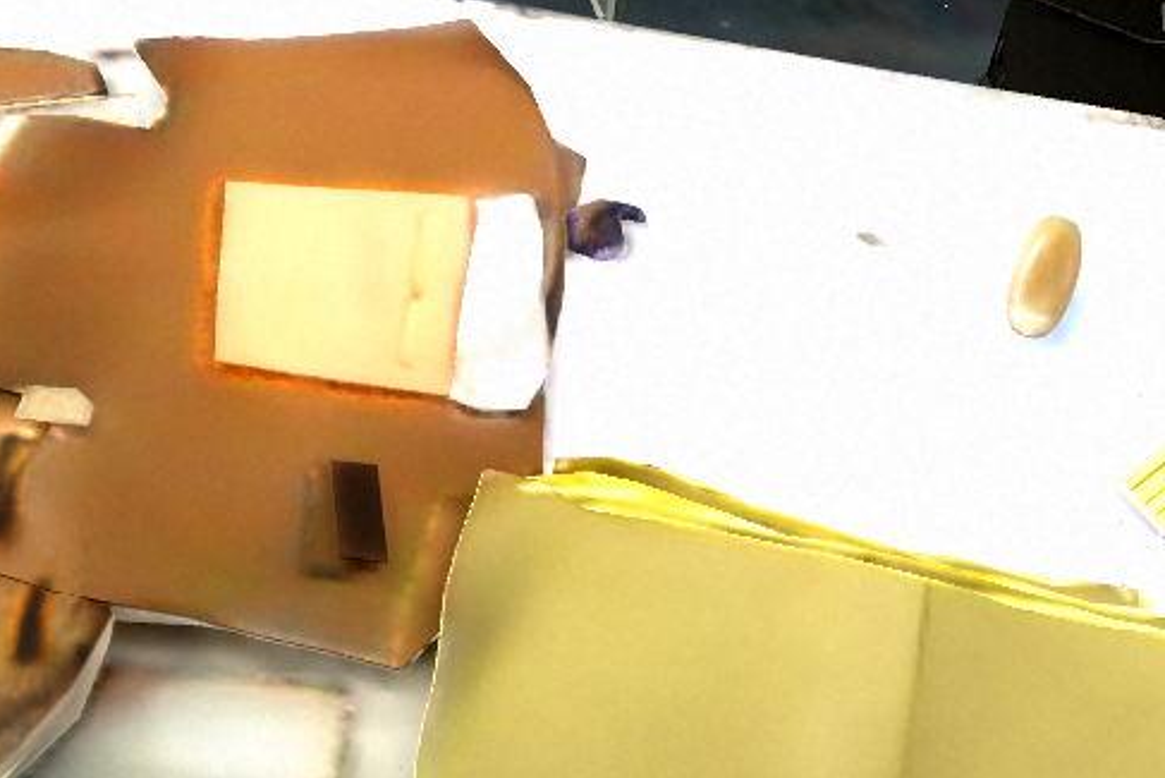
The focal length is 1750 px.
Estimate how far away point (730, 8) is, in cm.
254.8
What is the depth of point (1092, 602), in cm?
133.6
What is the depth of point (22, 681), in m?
1.241
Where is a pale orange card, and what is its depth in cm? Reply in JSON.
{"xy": [326, 295], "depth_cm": 142.7}
